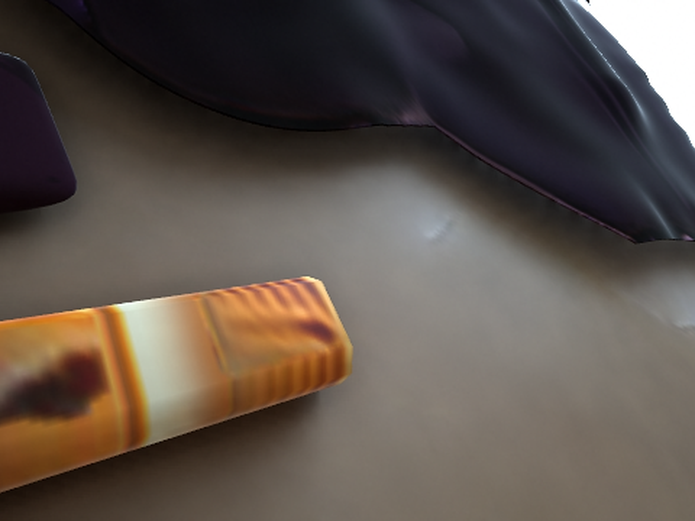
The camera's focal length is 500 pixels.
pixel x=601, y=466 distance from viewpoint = 20 centimeters
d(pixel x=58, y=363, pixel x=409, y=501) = 11 centimeters
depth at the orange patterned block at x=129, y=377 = 12 centimeters
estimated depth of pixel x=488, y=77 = 32 centimeters
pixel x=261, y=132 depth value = 23 centimeters
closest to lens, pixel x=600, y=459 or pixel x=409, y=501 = Pixel x=409, y=501
